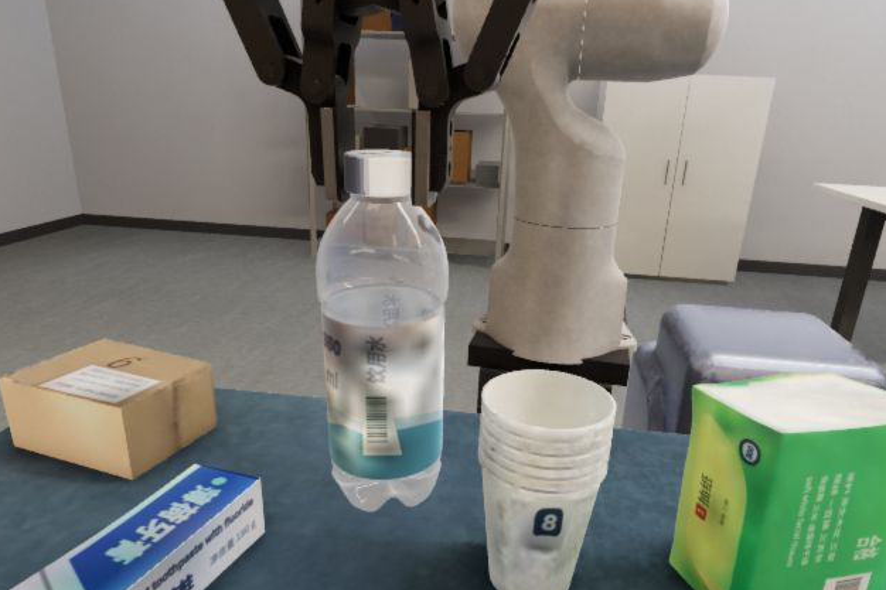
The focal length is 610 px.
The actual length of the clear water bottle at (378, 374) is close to 139 mm.
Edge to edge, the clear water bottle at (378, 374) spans 53 mm.
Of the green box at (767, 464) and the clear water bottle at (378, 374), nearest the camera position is the clear water bottle.
